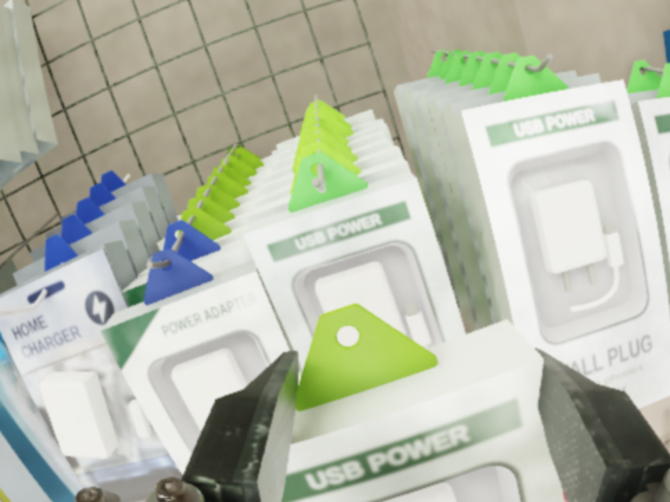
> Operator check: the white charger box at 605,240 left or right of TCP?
Right for the white charger box at 605,240.
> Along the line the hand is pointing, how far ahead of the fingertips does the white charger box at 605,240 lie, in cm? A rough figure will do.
About 13 centimetres along the axis.
